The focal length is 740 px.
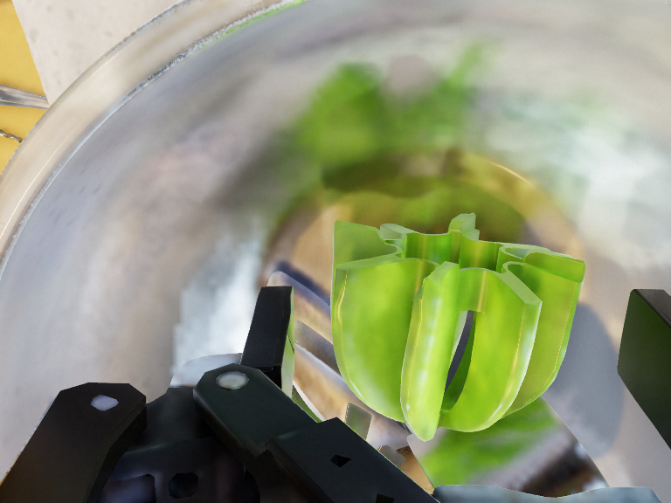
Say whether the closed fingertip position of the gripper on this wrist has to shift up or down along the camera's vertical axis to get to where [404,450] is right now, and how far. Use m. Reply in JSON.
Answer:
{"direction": "down", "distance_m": 0.048}

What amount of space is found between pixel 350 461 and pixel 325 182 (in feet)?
0.381

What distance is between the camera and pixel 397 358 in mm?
175

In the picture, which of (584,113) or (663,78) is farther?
(584,113)

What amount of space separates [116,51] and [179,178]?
6.2 centimetres

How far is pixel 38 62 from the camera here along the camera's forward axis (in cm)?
19.0

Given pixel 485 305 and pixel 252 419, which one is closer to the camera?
pixel 252 419

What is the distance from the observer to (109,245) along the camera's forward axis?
6.61 inches

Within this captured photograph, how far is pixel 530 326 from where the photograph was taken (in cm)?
15.2

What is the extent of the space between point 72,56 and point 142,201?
50mm

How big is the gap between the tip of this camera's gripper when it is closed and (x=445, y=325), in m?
0.011

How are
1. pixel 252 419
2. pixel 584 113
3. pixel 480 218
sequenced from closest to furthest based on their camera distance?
pixel 252 419 → pixel 584 113 → pixel 480 218

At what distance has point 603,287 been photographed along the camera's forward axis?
20.6cm

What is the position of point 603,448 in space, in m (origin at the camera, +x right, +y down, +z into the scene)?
(0.077, 0.057, 0.213)

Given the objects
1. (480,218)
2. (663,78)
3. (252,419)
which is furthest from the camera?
(480,218)

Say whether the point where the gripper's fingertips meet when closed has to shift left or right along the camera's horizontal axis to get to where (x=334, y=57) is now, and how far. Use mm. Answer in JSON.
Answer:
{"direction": "left", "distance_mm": 27}

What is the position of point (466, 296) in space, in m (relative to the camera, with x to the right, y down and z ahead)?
(0.029, 0.010, 0.165)

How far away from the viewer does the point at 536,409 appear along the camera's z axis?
0.185 m

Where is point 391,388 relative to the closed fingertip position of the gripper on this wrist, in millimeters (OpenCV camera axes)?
(-13, 19, 7)

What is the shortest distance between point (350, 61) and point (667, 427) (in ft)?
0.326

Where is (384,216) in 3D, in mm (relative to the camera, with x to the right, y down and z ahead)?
(14, -10, 203)

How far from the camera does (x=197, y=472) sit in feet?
0.370

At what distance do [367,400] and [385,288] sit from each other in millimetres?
30

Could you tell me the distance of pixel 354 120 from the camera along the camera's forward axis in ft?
0.605

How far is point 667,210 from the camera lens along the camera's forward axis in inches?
7.22

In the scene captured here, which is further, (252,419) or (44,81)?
(44,81)
